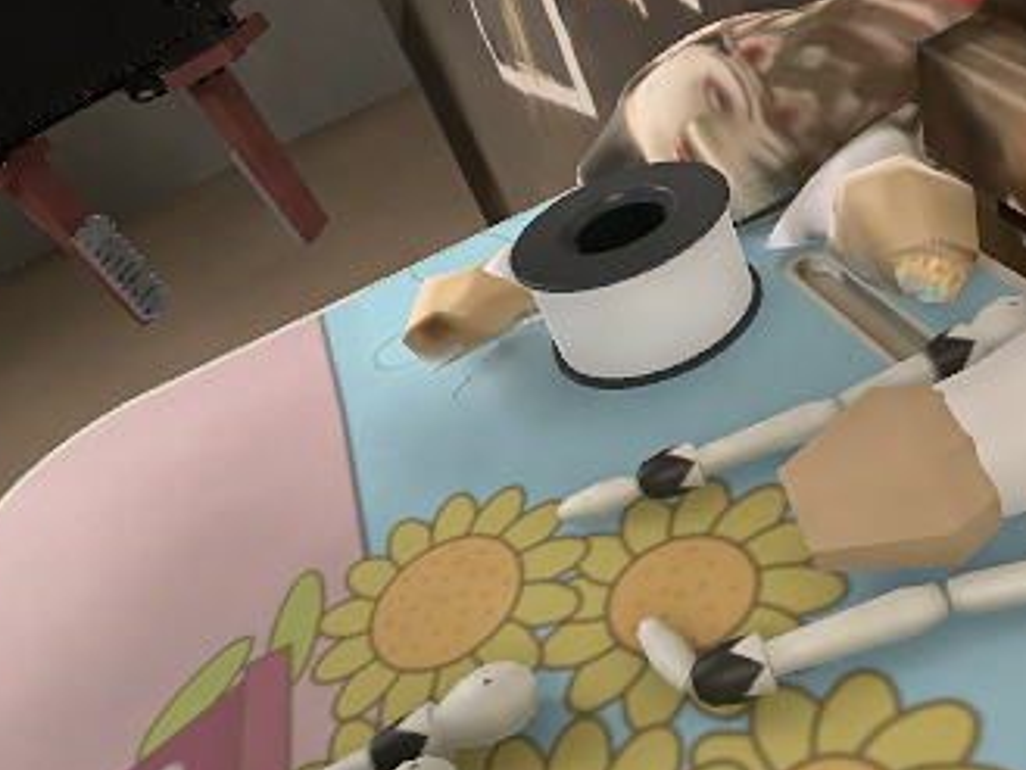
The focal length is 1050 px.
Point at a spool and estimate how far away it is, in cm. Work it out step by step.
Position in the image: (647, 282)
Endpoints: (546, 321), (735, 230)
Span in the image = √((735 − 546)² + (321 − 230)²) = 210 px
Actual span ≈ 7.7 cm
Depth = focal length × actual span / span in the image = 1050 × 7.7 / 210 = 38.5 cm
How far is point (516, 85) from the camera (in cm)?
86.5
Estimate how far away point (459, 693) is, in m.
0.261
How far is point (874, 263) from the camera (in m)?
0.339
